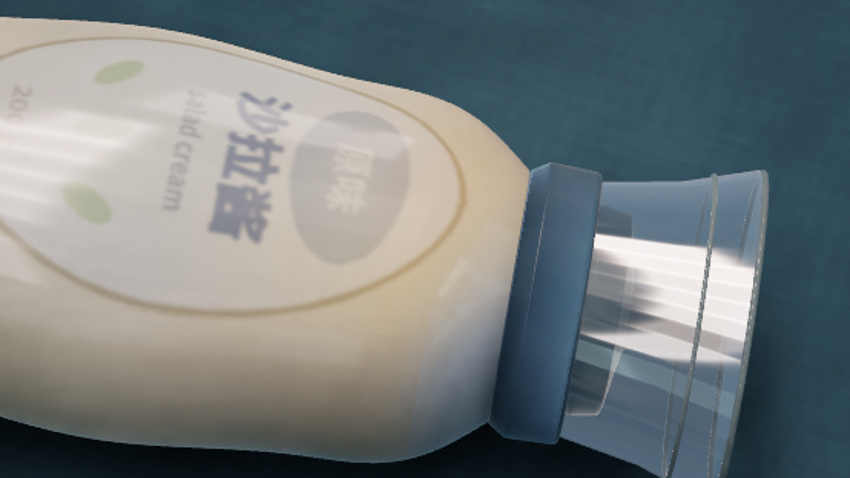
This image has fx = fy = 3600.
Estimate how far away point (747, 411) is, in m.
0.585
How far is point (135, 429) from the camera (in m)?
0.550
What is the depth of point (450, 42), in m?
0.630
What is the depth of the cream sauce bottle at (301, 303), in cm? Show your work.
Physical span ≈ 6.0 cm
Endpoints: (289, 454), (322, 70)
Apparent span = sqrt((322 - 289)^2 + (454 - 70)^2) = 385 px
Depth = focal length * physical span / apparent span = 3600 * 6.0 / 385 = 56.1 cm
